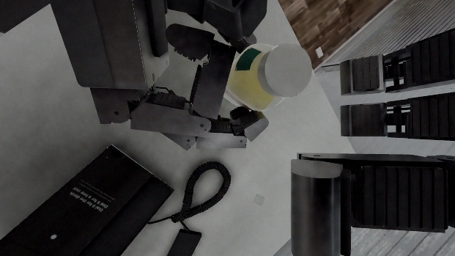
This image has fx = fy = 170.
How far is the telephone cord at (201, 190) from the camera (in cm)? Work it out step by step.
Real span ~ 13.7 cm
Edge pixels: (174, 222), (224, 165)
Span in the image = sqrt((224 - 174)**2 + (222 - 165)**2) = 76 px
Distance = focal length * real span / span in the image = 170 * 13.7 / 76 = 30.6 cm
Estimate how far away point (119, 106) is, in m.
0.110
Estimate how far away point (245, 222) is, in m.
0.387
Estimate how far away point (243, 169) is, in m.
0.355
